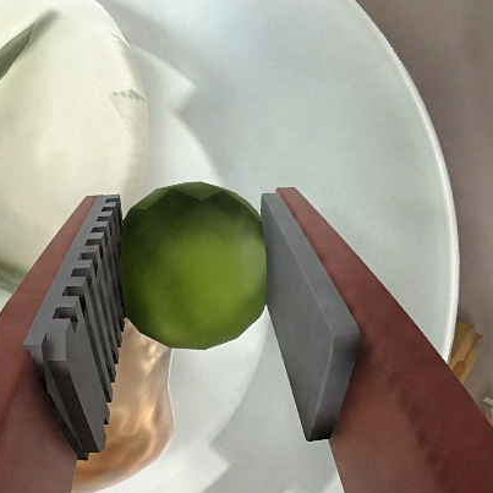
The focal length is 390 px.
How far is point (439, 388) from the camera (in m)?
0.028
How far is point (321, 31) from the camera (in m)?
0.090
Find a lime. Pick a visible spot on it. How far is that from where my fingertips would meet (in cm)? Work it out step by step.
Where the fingertips would meet: at (192, 238), depth ~ 7.5 cm
Lime: at (182, 245), depth ~ 6.3 cm
Forward = object depth - fingertip depth = 6.3 - 7.5 = -1.2 cm
Right of the fingertips ~ -0.1 cm
Down from the fingertips ~ 0.2 cm
Distance = sqrt(forward**2 + right**2 + down**2) = sqrt((-1.2)**2 + (-0.1)**2 + 0.2**2) = 1.2 cm
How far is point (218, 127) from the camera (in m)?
0.116
